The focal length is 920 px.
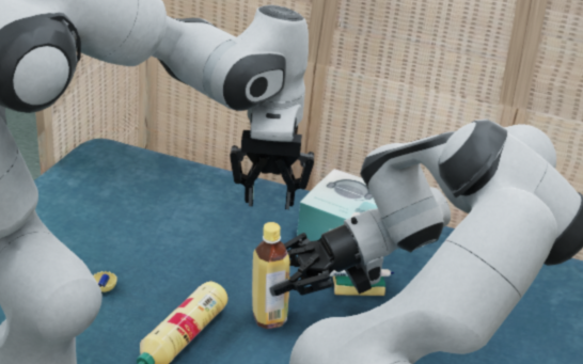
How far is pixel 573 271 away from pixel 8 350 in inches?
45.24

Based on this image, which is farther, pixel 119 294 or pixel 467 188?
pixel 119 294

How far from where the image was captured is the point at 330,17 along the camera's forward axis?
2111mm

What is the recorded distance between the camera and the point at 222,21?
225.3cm

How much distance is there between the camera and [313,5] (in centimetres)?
211.2

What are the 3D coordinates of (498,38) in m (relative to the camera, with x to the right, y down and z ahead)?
(0.454, -0.314, 2.026)

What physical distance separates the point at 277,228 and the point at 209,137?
0.896 meters

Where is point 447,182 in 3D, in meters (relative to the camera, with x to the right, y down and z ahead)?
(0.197, 0.000, 1.161)

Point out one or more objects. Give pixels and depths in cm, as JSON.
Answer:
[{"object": "corn tea bottle", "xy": [264, 265], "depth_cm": 157.5}, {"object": "yellow bottle", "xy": [160, 342], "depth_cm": 152.9}]

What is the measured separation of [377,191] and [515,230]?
0.514 metres

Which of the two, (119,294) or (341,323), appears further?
(119,294)

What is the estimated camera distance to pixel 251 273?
178.8 cm

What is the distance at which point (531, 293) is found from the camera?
180.3cm

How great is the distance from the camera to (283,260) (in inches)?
62.20

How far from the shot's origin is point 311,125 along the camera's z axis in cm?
226.1

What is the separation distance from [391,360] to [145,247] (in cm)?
88.5

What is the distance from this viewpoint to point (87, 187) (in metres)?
1.997

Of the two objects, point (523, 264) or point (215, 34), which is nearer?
point (523, 264)
